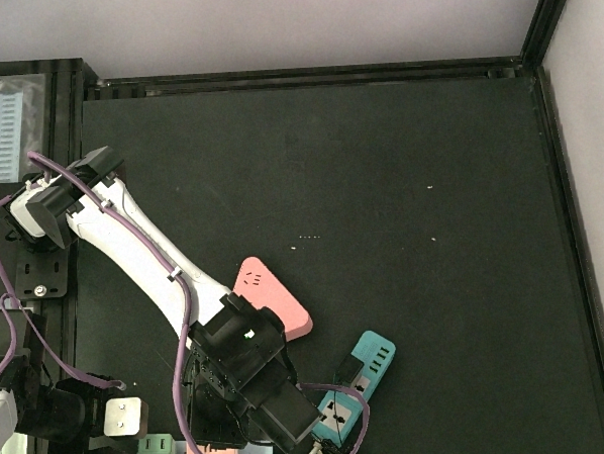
Prompt: Say how much deeper the surface at (7, 174) sits than the surface at (210, 394). Give it in centimeters.
Response: 41.7

Prompt: depth check: the surface at (483, 420) vs the surface at (214, 330), which is farther
Response: surface at (483, 420)

Prompt: Tell me the distance from the viewpoint to the green plug @ (153, 451). Give it in centimeters.
Response: 119.9

